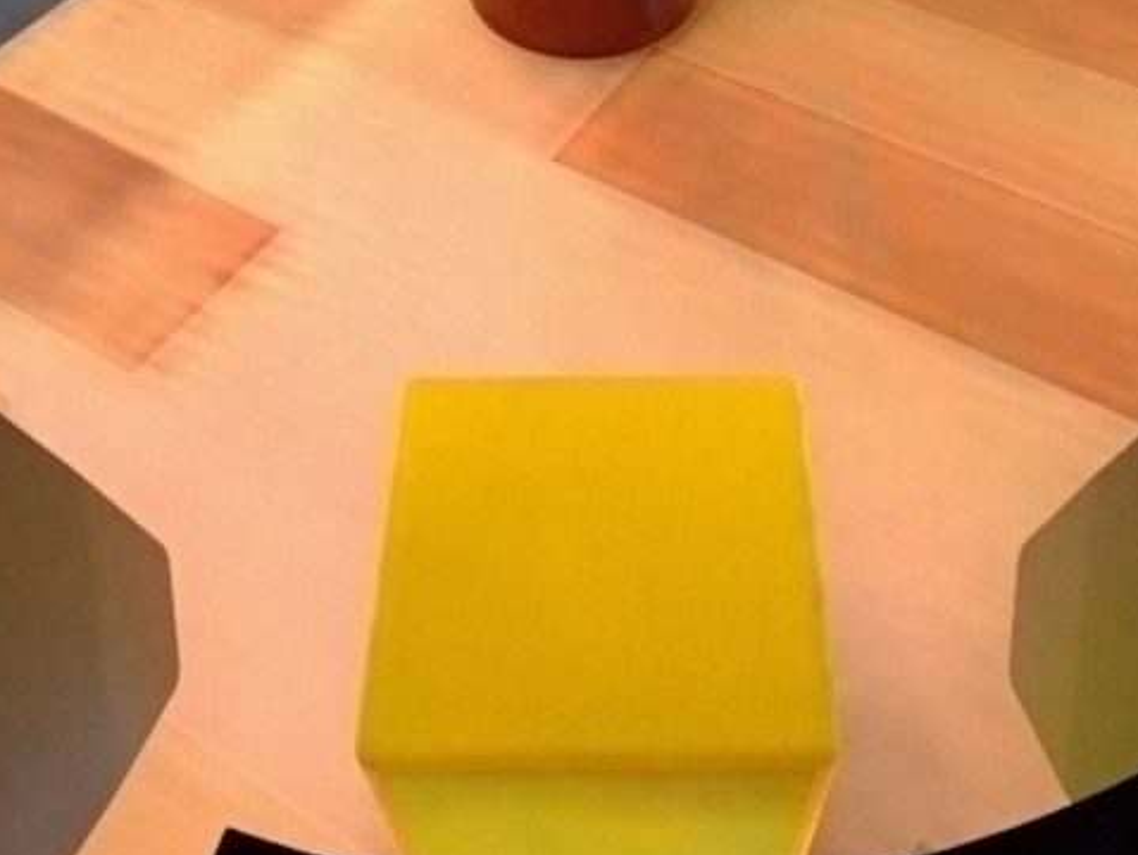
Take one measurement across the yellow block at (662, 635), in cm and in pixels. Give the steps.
Real span ≈ 2.8 cm
Edges: (369, 635), (828, 635)
Span in the image = 828 − 369 = 459 px
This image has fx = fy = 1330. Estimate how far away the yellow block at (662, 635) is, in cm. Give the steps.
Distance from the camera = focal length × real span / span in the image = 1330 × 2.8 / 459 = 8.1 cm
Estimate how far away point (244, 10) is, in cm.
21.6
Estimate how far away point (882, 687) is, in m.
0.14
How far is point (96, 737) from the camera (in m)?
0.09
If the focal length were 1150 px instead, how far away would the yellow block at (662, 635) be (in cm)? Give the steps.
Distance from the camera = focal length × real span / span in the image = 1150 × 2.8 / 459 = 7.0 cm
